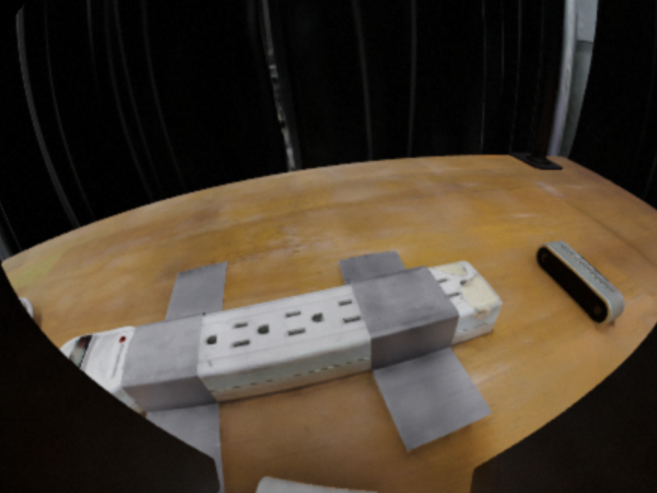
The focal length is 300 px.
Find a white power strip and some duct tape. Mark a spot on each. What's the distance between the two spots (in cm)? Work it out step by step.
White power strip: pixel (298, 346), depth ≈ 13.6 cm
Duct tape: pixel (427, 317), depth ≈ 14.7 cm
Offset across the image ≈ 6.3 cm
Depth offset = 14.7 - 13.6 = 1.1 cm
Distance = √(offset across the image² + depth offset²) = √(6.3² + 1.1²) = 6.4 cm
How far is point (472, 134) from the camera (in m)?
0.483
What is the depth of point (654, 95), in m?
0.299
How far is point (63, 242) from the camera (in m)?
0.298
